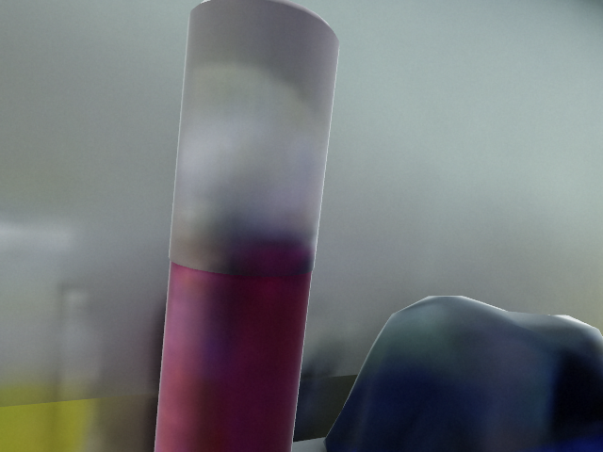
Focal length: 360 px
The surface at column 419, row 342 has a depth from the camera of 0.21 m.
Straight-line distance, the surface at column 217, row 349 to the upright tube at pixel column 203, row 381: 0.01 m.
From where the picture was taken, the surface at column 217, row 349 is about 0.11 m away.
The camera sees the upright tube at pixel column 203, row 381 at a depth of 0.11 m.
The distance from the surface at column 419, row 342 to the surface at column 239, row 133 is 0.16 m.
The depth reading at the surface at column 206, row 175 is 0.11 m.
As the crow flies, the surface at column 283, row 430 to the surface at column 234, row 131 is 0.10 m.
